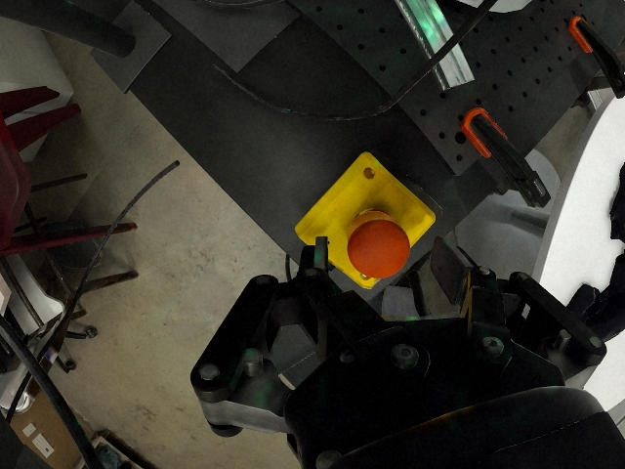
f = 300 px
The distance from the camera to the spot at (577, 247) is 372 millimetres.
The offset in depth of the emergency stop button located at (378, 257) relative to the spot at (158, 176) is -84 millimetres.
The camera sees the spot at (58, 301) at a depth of 780 millimetres.
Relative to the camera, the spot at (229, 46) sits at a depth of 229 millimetres.
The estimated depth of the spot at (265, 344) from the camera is 100 millimetres.
